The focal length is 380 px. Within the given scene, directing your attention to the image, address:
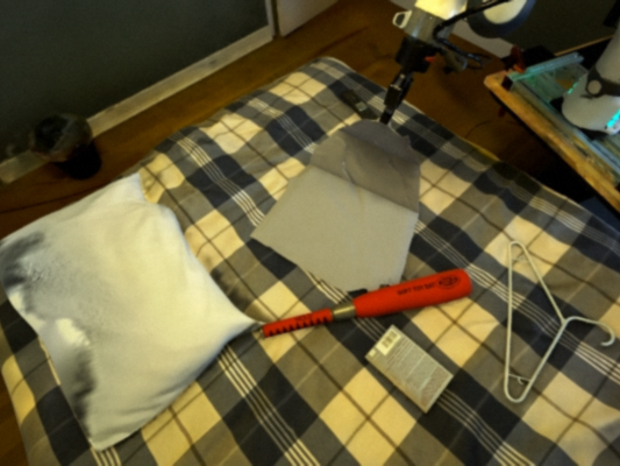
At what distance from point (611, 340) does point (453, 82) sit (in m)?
1.885

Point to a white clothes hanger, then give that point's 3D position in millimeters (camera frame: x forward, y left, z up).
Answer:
(508, 331), at (917, -476, -235)

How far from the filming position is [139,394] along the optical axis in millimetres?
809

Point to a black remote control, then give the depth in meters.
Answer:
[347, 96], 1.353 meters

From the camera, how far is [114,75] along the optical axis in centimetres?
211.7

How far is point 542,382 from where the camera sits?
2.832 feet

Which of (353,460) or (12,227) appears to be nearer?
(353,460)

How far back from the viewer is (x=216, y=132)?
1.242 metres

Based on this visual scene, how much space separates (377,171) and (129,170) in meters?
0.793

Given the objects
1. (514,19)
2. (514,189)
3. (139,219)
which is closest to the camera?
(514,19)

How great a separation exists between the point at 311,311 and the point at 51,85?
1.895 metres

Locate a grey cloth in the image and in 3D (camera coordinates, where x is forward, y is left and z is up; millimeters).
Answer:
(366,185), at (1139, -170, 141)

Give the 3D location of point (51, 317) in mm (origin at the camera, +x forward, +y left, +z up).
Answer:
(881, 598, -195)

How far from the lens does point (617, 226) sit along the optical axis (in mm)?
1614

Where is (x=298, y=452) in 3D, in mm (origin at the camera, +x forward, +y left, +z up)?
(794, 24, -456)

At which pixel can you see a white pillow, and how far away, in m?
(114, 353), 0.810 m

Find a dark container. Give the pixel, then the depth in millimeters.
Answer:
[76, 150], 1857 millimeters

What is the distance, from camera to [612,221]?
162.6 centimetres

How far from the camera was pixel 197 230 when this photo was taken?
1087 mm

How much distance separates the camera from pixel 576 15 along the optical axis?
6.650 feet

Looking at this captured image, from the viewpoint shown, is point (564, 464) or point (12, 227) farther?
point (12, 227)

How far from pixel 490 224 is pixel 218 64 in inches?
82.63

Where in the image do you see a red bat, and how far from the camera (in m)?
[361,306], 0.929 m
